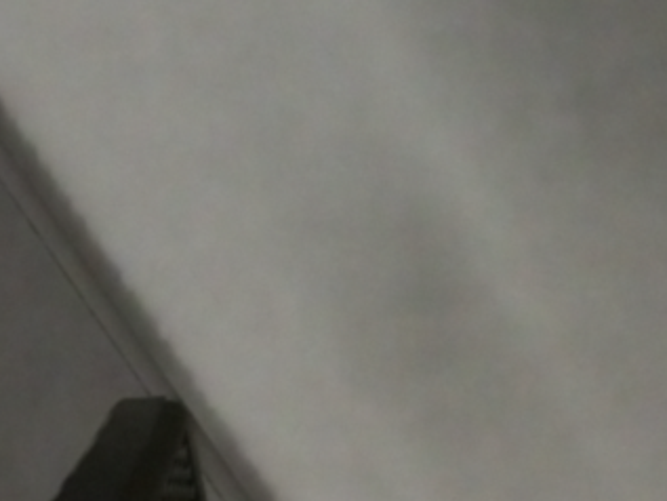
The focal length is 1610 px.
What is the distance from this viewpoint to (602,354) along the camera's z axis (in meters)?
0.24

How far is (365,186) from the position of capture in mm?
247

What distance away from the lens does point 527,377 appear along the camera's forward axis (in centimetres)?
24.5

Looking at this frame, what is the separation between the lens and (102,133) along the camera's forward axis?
0.25 metres

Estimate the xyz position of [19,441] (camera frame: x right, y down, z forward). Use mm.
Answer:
(-45, 28, 242)

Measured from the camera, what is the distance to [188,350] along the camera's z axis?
0.826 feet

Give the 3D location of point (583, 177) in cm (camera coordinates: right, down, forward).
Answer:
(3.8, -1.1, 24.2)

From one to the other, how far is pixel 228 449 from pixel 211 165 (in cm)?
4.3

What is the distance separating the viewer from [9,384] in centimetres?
24.2

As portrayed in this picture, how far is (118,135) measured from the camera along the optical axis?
252 millimetres

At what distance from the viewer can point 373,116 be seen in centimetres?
24.6

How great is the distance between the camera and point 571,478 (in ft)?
0.80

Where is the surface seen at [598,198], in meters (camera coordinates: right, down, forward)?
(0.040, -0.008, 0.242)
